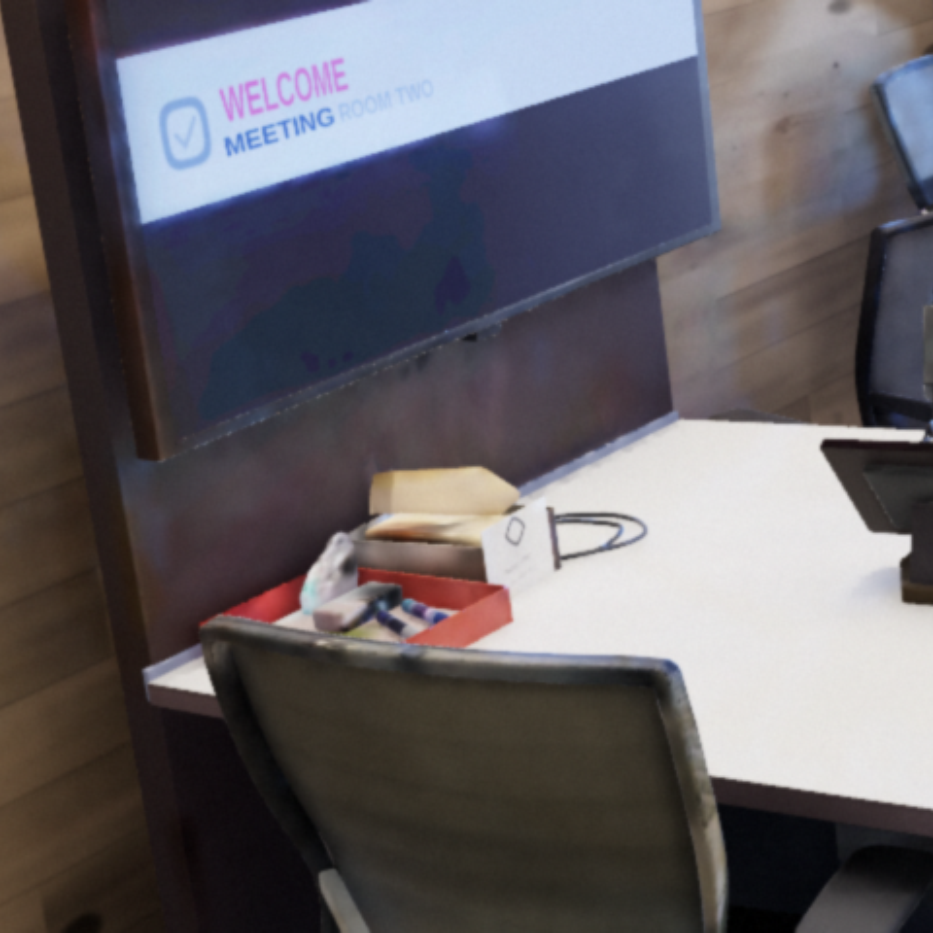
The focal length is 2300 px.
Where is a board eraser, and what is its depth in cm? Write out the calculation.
Pixel: (354, 607)
Endpoints: (317, 628), (400, 586)
Apparent size = √((400 − 317)² + (628 − 586)²) = 93 px
Real size ≈ 12.2 cm
Depth = focal length × real size ÷ apparent size = 2300 × 12.2 ÷ 93 = 301.7 cm
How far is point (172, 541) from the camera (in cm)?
281.0
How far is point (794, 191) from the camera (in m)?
4.42
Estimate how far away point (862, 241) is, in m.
4.63
